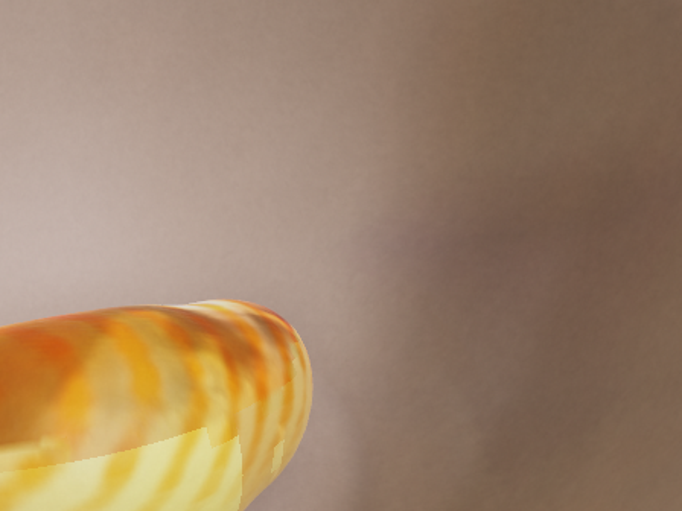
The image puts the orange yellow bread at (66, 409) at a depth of 10.9 centimetres.
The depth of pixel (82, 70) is 20.0 centimetres.
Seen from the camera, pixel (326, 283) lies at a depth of 20.2 centimetres.
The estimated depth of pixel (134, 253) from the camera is 20.4 centimetres.
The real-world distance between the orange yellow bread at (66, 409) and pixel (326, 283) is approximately 10.0 centimetres.
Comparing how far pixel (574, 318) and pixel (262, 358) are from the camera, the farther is pixel (574, 318).
